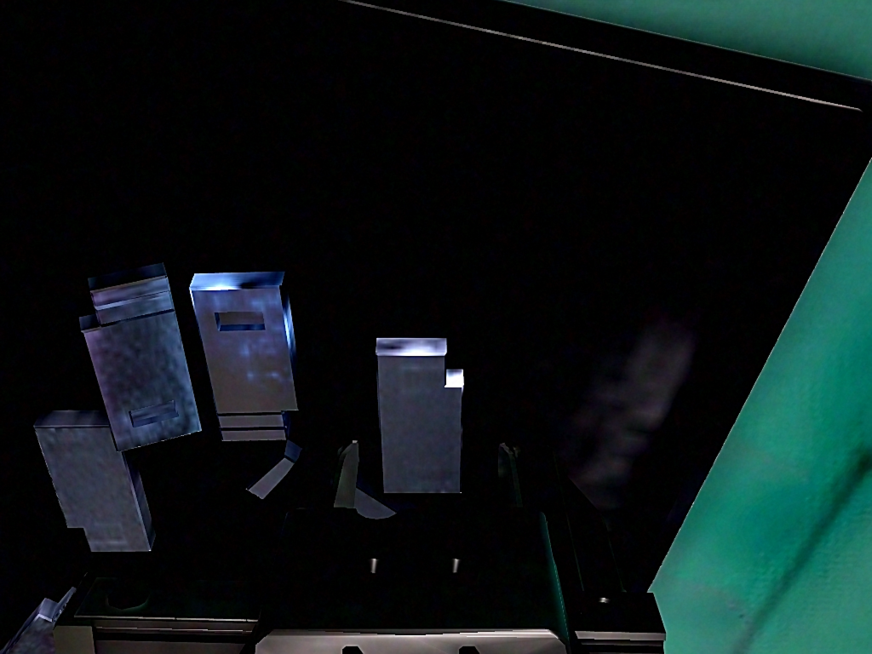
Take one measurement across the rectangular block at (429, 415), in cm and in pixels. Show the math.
Real size ≈ 1.9 cm
Opposite edges: (378, 415), (463, 415)
Size in the image = 463 - 378 = 85 px
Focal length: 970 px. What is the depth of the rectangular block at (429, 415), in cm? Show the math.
Depth = focal length * real size / size in the image = 970 * 1.9 / 85 = 21.7 cm
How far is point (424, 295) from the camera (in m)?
0.20
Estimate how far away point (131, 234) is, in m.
0.20
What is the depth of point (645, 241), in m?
0.20
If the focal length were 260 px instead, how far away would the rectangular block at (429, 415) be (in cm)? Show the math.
Depth = focal length * real size / size in the image = 260 * 1.9 / 85 = 5.8 cm
